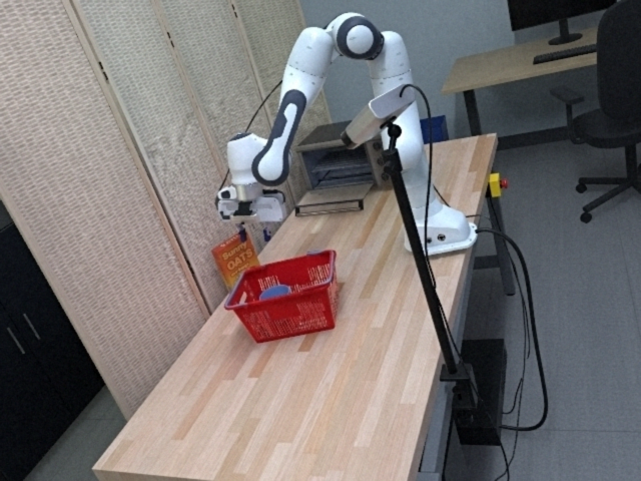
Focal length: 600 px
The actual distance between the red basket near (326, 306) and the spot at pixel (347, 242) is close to 1.7 feet.
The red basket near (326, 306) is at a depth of 5.2 feet.
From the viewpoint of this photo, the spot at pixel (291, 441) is 4.2 feet away.
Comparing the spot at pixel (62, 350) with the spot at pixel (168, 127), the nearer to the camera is the spot at pixel (168, 127).
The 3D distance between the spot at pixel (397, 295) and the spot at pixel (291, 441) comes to 1.8 feet.
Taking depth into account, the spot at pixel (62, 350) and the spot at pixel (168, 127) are 5.2 feet apart.
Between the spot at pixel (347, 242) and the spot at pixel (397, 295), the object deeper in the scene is the spot at pixel (347, 242).
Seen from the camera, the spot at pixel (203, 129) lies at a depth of 6.5 feet.
